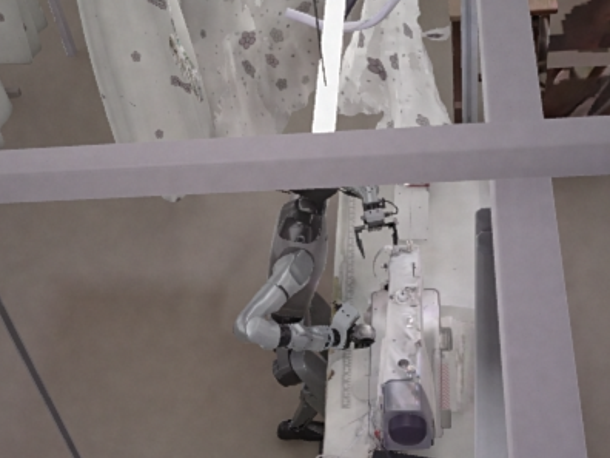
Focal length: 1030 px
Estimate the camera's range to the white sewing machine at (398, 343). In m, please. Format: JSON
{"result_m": 2.41}

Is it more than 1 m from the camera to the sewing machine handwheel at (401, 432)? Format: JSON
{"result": true}

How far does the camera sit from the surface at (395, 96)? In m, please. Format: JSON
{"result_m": 3.24}

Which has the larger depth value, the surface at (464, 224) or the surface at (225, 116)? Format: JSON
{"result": "surface at (225, 116)"}

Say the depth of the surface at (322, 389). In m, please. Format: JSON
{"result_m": 2.83}

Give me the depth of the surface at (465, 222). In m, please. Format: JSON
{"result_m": 2.97}

